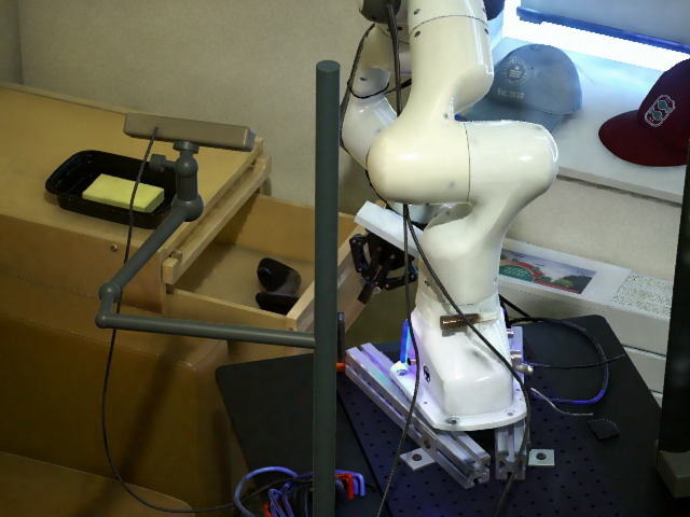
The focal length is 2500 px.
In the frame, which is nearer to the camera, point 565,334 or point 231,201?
point 565,334

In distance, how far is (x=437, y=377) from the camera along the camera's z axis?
3.413 m

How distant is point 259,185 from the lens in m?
4.207

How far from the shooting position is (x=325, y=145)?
2878mm

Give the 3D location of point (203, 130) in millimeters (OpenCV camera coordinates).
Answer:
(-184, -165, 3233)

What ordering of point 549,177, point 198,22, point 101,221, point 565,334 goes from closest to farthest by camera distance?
point 549,177 < point 565,334 < point 101,221 < point 198,22

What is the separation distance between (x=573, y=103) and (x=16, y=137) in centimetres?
94.1

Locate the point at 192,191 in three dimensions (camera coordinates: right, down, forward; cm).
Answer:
(-19.8, -8.7, 324.1)

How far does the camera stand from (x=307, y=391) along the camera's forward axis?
3.600 meters

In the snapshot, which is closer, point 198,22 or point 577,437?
point 577,437

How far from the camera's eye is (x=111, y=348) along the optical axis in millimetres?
3316

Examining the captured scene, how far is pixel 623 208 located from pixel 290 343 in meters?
1.190

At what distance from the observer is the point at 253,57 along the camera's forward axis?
4269mm

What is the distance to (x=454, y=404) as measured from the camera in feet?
11.162

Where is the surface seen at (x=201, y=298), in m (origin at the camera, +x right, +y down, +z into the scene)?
(-0.229, 0.064, 3.977)

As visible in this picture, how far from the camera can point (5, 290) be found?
3.898m

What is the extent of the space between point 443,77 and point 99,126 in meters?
1.077

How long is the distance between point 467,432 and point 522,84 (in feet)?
2.818

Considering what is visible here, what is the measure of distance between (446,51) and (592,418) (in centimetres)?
58.3

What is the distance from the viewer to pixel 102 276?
3.994 meters

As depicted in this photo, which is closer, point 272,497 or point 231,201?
point 272,497

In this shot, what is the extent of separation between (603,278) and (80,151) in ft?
2.950

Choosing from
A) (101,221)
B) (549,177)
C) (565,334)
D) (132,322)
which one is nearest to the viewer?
(132,322)
